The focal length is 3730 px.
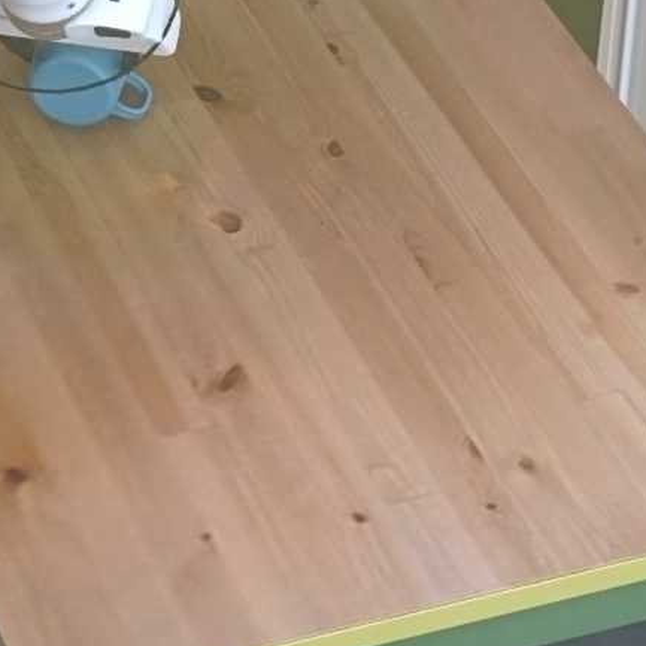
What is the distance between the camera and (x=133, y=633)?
2.806m

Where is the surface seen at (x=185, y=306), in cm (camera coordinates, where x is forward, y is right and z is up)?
(312.2, -11.5, 1.4)

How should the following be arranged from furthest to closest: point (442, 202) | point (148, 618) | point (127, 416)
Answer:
point (442, 202), point (127, 416), point (148, 618)

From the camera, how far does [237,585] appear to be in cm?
285.1

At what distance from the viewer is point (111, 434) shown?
2.988 m

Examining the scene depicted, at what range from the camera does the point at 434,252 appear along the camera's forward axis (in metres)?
3.191

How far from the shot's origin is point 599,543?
2902mm

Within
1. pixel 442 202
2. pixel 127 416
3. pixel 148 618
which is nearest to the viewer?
pixel 148 618

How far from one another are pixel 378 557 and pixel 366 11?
0.763m

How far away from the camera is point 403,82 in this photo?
11.127 feet

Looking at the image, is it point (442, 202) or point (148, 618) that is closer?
point (148, 618)

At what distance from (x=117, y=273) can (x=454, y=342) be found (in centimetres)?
29.5

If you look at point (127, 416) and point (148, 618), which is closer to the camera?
point (148, 618)

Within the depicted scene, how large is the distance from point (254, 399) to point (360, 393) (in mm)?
87

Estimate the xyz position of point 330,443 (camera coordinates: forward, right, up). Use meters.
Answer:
(2.987, 0.006, -0.097)

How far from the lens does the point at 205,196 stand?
10.649 feet

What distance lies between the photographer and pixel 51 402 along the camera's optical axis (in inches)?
118.83

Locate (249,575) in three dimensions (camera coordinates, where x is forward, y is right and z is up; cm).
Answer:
(286.1, -5.6, -19.4)

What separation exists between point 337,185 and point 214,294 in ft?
0.626

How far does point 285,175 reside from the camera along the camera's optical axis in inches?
128.88

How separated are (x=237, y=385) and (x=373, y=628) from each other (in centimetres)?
29.8

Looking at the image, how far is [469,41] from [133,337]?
538mm
